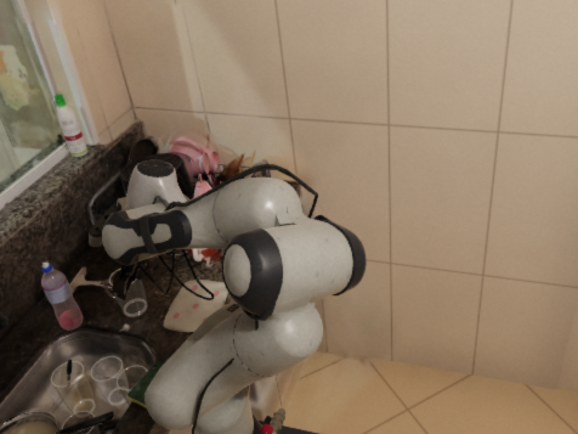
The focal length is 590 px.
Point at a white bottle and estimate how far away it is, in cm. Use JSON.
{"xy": [69, 117], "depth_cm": 179.4}
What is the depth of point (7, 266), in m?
1.60
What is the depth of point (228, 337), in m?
0.88
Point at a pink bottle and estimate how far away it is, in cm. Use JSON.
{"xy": [63, 294], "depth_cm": 155.3}
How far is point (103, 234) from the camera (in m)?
1.05
